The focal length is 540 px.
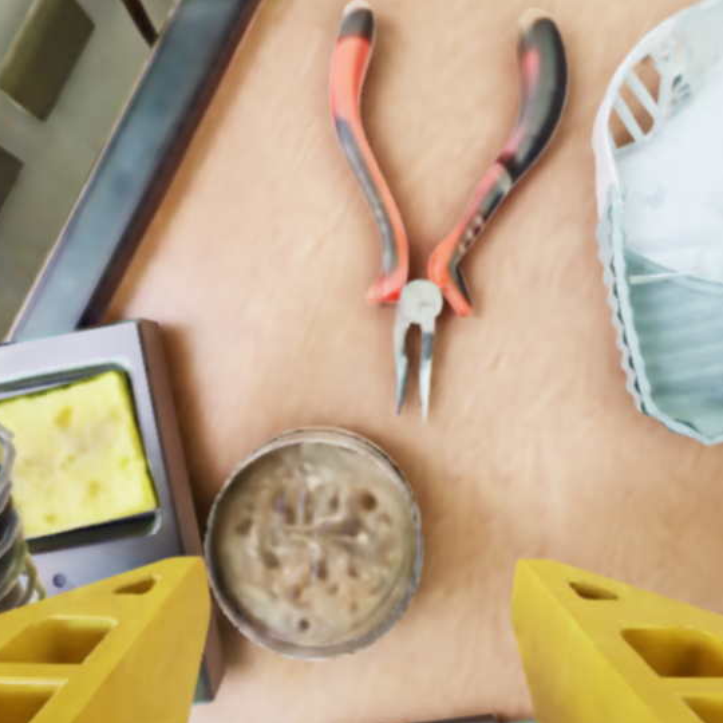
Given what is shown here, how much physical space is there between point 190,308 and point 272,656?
0.115 m

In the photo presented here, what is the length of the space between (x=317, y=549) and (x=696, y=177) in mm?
156

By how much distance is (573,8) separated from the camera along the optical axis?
0.178 meters

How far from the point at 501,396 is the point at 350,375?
0.049 metres

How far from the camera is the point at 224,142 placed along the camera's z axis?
174 mm

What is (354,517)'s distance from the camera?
0.155 metres

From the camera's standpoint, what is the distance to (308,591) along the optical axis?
0.154m

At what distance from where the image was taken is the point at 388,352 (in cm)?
17.5

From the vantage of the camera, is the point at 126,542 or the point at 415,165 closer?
the point at 126,542

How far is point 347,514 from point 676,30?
0.159 m

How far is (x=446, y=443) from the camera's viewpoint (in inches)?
6.88

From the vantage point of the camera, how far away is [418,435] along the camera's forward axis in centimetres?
17.5

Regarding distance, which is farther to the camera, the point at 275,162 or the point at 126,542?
the point at 275,162

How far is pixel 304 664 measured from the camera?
17.2 cm

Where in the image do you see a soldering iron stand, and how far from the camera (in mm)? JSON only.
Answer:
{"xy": [176, 514], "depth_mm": 155}

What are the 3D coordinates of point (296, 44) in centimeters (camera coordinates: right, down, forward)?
(-2.2, -10.5, 17.6)

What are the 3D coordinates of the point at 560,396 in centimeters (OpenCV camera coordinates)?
(6.2, 1.1, 17.6)
